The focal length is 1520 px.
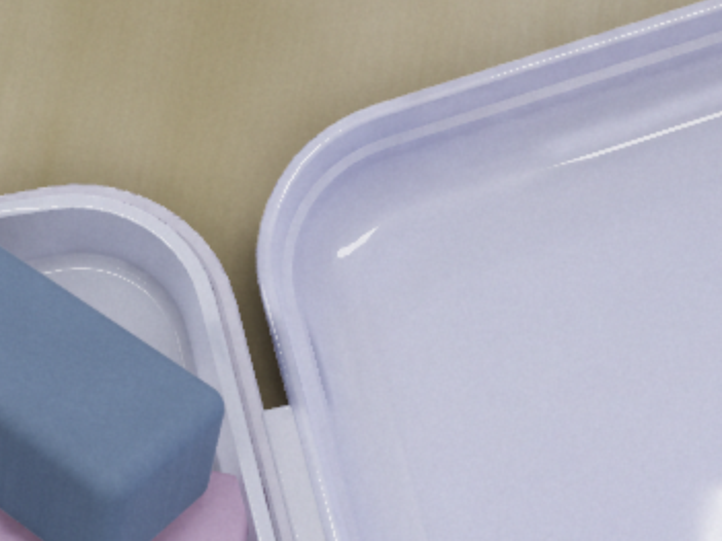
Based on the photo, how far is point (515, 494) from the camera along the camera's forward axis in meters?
0.18

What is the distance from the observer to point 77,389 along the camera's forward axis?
151 millimetres

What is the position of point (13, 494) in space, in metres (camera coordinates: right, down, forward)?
(-0.036, 0.023, 0.153)

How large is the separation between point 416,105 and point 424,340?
0.093 ft

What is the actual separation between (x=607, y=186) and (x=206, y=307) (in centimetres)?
5.2

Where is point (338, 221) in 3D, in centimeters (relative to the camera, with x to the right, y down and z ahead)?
(-0.3, -0.6, 19.0)

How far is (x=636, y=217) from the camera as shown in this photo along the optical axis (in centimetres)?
18.6

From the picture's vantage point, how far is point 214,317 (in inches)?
6.73

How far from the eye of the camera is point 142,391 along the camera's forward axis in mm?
153

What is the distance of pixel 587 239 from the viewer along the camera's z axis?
18.6 centimetres

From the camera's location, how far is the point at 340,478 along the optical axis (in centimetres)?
17.3

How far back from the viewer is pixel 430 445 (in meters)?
0.18

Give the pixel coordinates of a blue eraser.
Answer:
[23,363]
